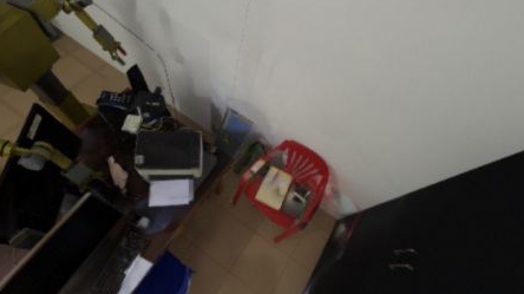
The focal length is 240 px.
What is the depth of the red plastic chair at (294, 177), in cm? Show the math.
Physical size ≈ 62.0 cm
Edge pixels: (263, 213), (316, 153)
Apparent size = √((316 − 263)² + (213 − 153)²) = 80 px
Depth = focal length × physical size ÷ apparent size = 240 × 62.0 ÷ 80 = 186.0 cm
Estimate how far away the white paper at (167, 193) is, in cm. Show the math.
Physical size ≈ 22.0 cm
Edge pixels: (149, 193), (188, 193)
Apparent size = 188 − 149 = 39 px
Depth = focal length × physical size ÷ apparent size = 240 × 22.0 ÷ 39 = 135.4 cm
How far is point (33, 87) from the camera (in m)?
1.457
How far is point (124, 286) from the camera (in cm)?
128.5
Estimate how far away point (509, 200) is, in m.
0.898
